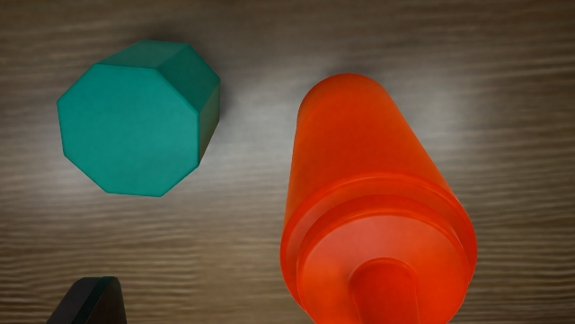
What's the image-vertical offset of the green block at (131, 122) from the gripper's line in the wrist camera? Answer in a sentence. Offset is 2.0 cm up.
Tell me the sideways distance I'd have to cover to line up with the green block at (131, 122). Tell me briefly. From here, 5.7 cm left.
What's the approach-axis offset to the green block at (131, 122) from the fingertips? Tell me briefly. The green block at (131, 122): 3.9 cm.
